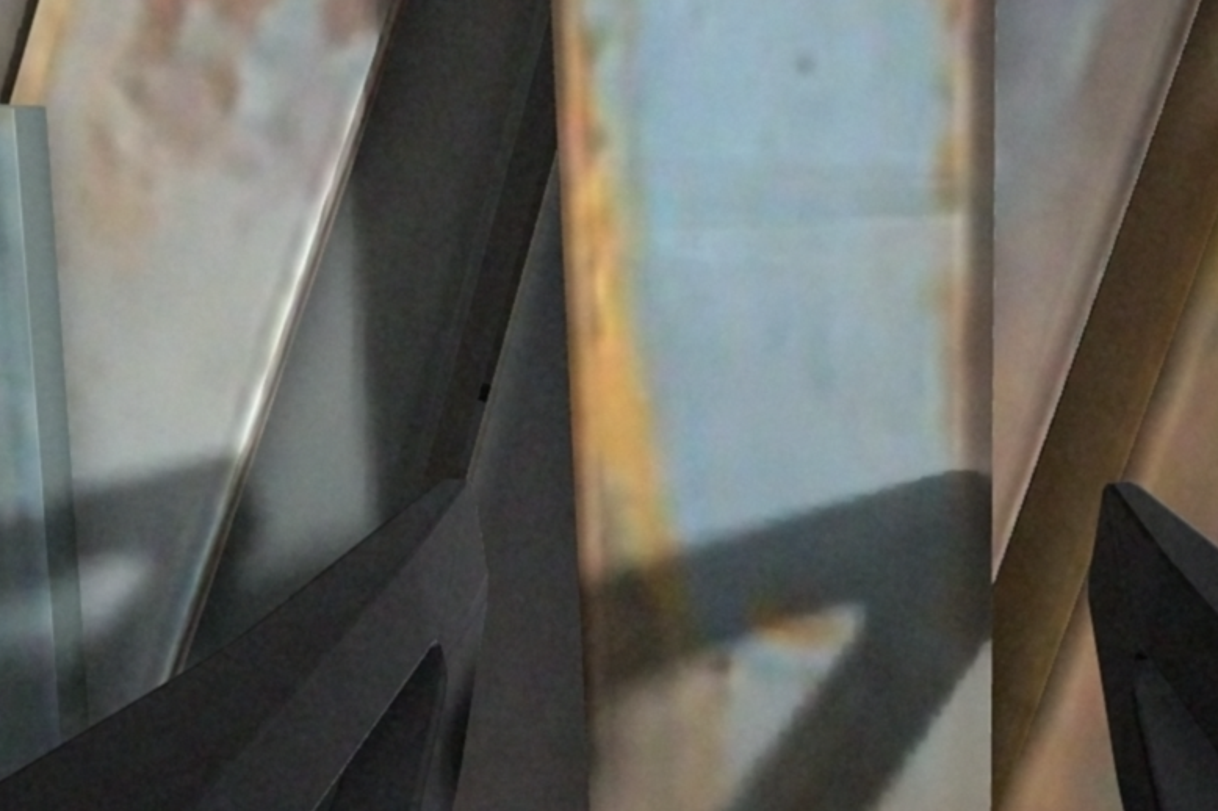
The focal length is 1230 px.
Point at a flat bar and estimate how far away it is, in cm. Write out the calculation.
Location: (174, 91)
Opposite edges: (11, 96), (338, 205)
Apparent size = sqrt((338 - 11)^2 + (205 - 96)^2) = 345 px
Real size: about 4.1 cm
Depth = focal length * real size / apparent size = 1230 * 4.1 / 345 = 14.6 cm
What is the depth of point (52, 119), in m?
0.150
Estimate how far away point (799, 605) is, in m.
0.126
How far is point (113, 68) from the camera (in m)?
0.149
